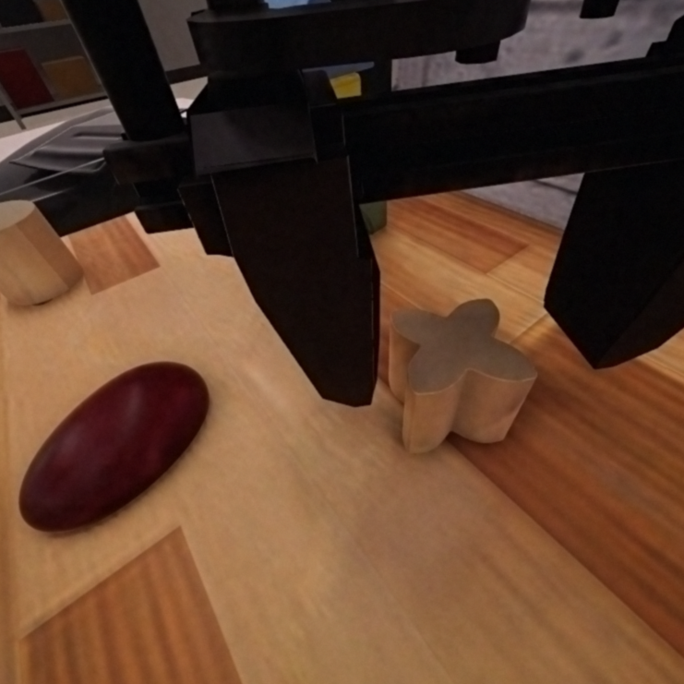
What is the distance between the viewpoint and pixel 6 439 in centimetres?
9.7

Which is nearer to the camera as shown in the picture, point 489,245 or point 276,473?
point 276,473

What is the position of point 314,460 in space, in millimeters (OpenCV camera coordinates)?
(-7, 29, 85)

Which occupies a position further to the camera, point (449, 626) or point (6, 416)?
point (6, 416)

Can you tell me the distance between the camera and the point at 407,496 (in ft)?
0.254

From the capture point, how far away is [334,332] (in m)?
0.050

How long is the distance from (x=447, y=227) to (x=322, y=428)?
0.353 ft

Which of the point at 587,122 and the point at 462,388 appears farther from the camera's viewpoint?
the point at 462,388

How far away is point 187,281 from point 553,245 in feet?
0.481

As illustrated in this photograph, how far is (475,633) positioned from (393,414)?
0.045 metres

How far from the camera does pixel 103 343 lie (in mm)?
120

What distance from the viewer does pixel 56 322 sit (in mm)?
130

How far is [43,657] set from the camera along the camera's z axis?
2.53 inches

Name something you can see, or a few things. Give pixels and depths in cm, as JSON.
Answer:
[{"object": "dark red egg", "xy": [108, 462], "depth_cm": 7.8}, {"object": "short bare wood cylinder", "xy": [24, 261], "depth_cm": 12.8}, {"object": "wooden plus", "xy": [482, 371], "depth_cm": 6.7}]

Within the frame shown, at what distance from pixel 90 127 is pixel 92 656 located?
439mm

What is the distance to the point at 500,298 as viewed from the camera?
0.118 metres

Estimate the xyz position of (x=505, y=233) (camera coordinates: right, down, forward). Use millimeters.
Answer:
(69, -46, 144)

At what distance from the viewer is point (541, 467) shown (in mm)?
79
